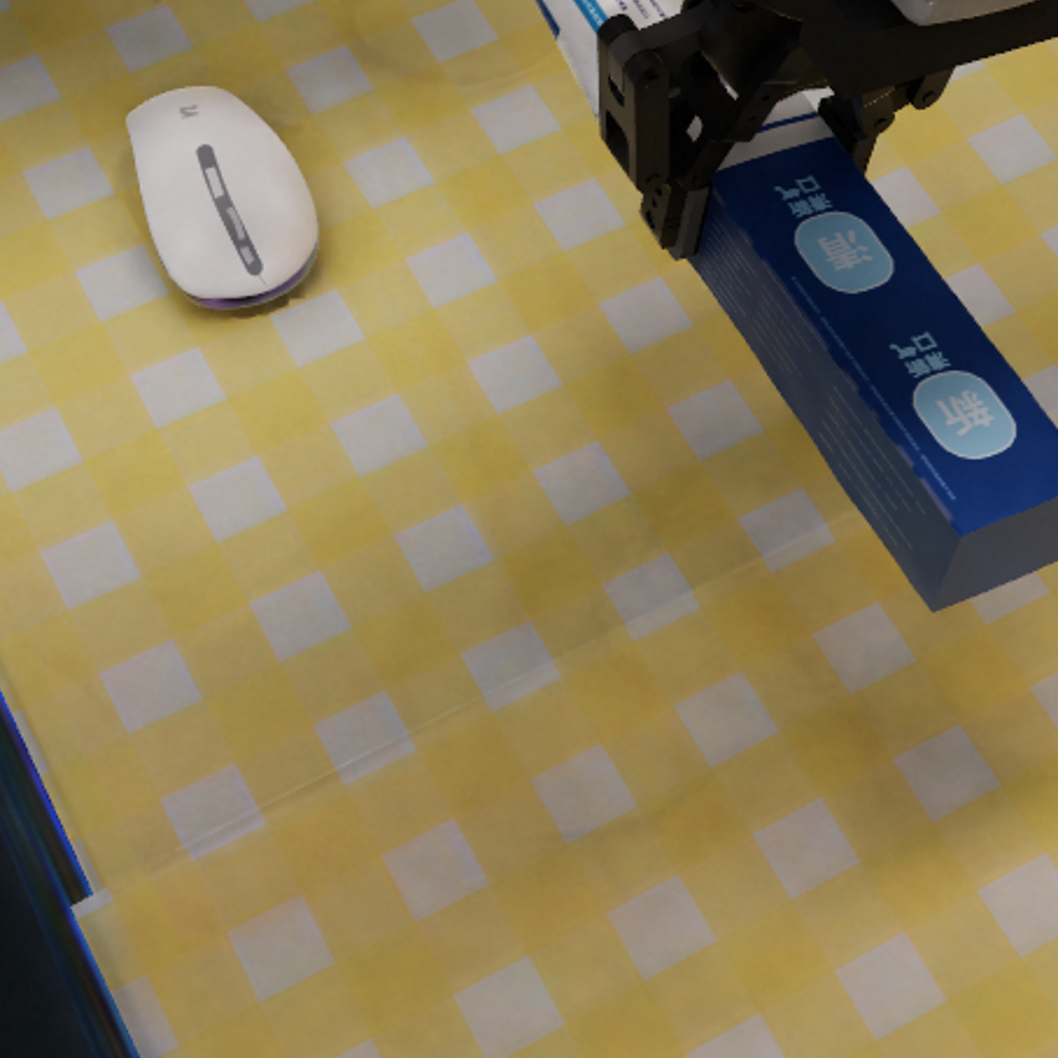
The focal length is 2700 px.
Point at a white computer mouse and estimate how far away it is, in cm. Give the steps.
Position in the image: (231, 243)
Opposite edges: (147, 220), (298, 170)
Apparent span = sqrt((298 - 147)^2 + (220 - 170)^2) = 159 px
True span ≈ 5.9 cm
Distance from the camera = focal length * true span / apparent span = 2700 * 5.9 / 159 = 100.2 cm
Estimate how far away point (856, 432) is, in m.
0.844
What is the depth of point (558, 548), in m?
0.965
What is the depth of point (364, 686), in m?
0.928
